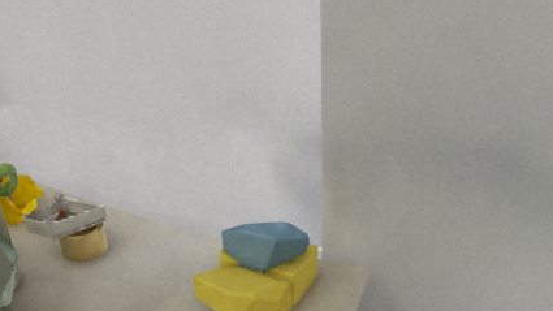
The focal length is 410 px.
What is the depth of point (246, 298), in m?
0.50
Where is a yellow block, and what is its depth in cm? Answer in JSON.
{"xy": [305, 266], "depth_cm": 58.7}
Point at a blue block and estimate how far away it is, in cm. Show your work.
Pixel: (255, 241)
Endpoints: (223, 251), (309, 241)
Size in pixels = √((309 − 223)² + (251 − 241)²) = 87 px
Actual size ≈ 12.8 cm
Distance = focal length × actual size ÷ size in pixels = 410 × 12.8 ÷ 87 = 60.3 cm
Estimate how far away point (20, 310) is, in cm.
47.0
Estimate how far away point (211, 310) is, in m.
0.55
